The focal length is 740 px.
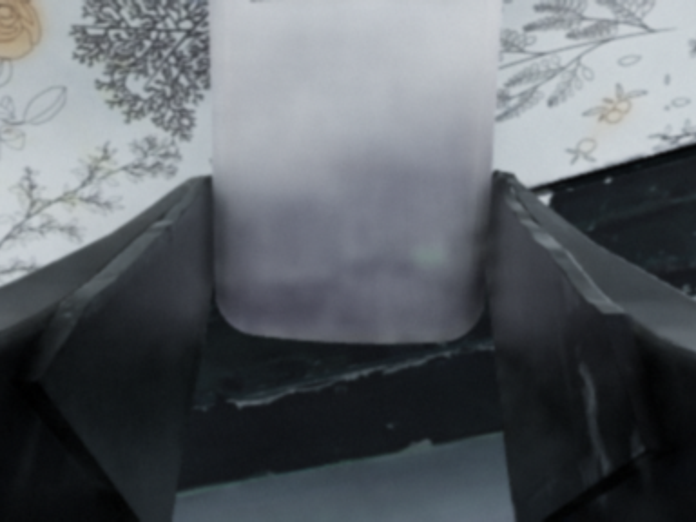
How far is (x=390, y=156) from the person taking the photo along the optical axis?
5.50 inches

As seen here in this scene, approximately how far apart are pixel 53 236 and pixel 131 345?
198mm

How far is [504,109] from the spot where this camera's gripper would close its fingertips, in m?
0.12

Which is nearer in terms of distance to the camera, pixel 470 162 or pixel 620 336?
pixel 620 336

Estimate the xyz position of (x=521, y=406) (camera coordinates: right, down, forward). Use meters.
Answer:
(0.028, 0.023, 0.121)

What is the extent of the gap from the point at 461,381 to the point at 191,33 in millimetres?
182

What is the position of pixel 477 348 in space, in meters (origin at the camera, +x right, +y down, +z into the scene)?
(0.054, 0.036, 0.310)

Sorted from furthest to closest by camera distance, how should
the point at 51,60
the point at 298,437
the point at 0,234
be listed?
the point at 298,437
the point at 0,234
the point at 51,60

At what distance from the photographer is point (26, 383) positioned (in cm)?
7.2

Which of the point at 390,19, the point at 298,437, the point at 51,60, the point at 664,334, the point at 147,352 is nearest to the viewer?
the point at 664,334

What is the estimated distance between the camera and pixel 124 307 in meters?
0.10

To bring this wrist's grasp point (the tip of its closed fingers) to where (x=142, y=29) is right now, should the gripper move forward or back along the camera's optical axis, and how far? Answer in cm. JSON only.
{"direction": "forward", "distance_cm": 8.6}

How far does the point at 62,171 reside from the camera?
26.2cm

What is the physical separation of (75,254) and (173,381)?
31 mm

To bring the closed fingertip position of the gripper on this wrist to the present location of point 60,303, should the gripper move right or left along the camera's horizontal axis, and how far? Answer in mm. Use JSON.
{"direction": "left", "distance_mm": 34}

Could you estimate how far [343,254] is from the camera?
144 millimetres

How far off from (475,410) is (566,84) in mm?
155

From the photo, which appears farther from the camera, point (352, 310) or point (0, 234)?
point (0, 234)

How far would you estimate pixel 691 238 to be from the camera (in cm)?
27.4

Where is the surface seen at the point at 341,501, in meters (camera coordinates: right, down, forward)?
(-0.003, 0.124, 0.383)

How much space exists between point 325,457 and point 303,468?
14 mm

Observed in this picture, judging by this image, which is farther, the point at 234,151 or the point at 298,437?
the point at 298,437

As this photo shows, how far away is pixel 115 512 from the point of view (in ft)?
0.34

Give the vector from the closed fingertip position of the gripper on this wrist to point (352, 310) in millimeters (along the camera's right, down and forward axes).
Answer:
(0, 29, 2)

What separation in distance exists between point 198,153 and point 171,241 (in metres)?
0.14

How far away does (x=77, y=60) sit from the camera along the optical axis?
23.6 cm

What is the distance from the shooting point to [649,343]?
76 mm
